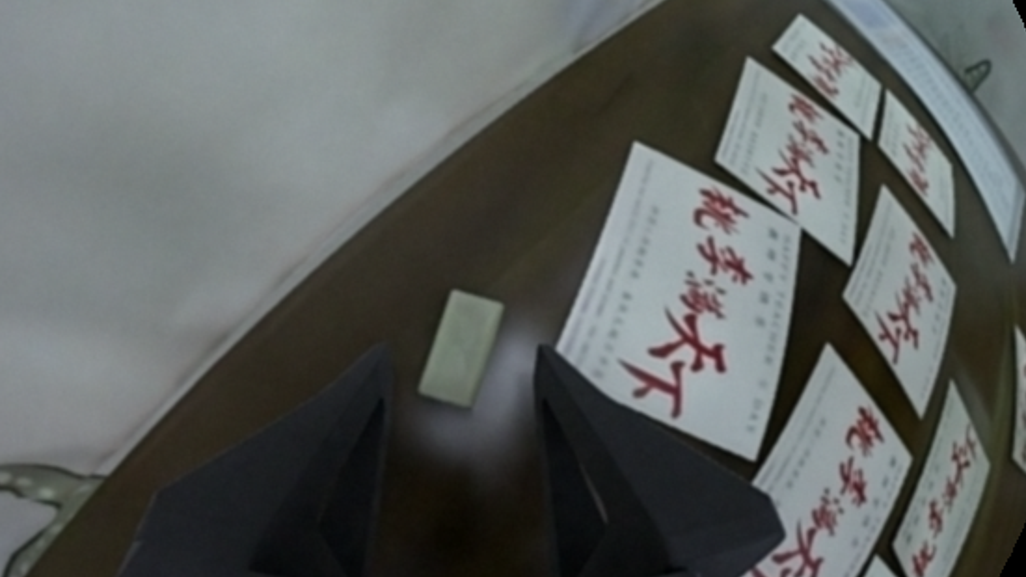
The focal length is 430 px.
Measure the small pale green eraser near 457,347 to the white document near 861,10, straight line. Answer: 53.0 centimeters
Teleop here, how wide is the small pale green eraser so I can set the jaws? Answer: 1.8 centimeters
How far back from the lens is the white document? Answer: 23.8 centimeters
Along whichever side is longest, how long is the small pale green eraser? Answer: 3.5 centimeters
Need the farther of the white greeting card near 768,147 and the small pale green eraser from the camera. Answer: the white greeting card
